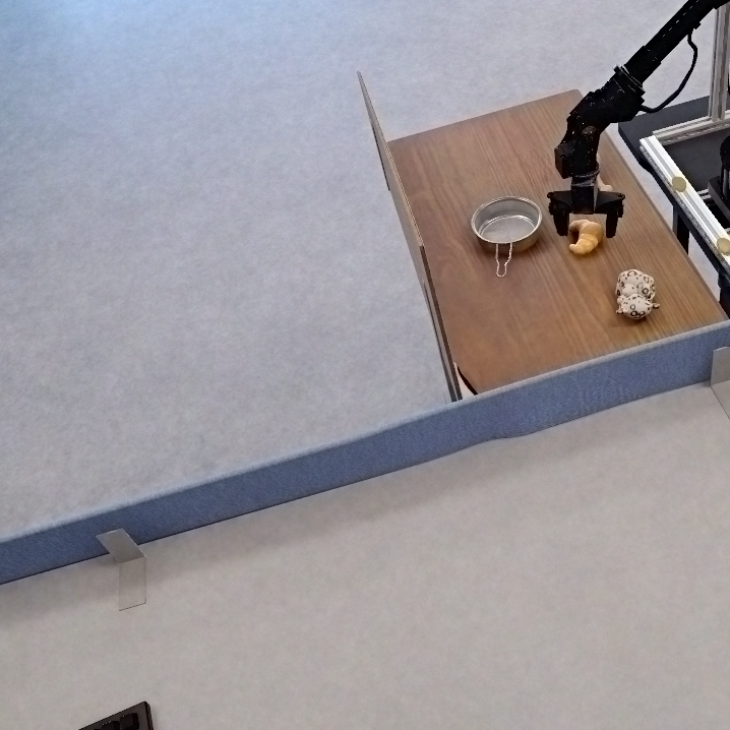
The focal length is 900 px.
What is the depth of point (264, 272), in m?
2.422
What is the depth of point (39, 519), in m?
2.002
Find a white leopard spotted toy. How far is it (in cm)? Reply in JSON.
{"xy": [631, 303], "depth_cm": 111.9}
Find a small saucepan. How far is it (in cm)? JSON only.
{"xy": [505, 227], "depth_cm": 130.3}
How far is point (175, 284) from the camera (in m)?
2.456
